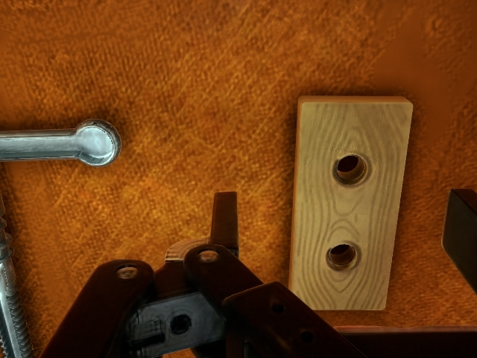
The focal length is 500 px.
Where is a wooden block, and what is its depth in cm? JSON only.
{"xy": [375, 127], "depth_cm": 17.7}
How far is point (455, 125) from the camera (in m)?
0.189
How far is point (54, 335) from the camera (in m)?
0.092
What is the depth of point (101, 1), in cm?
17.1
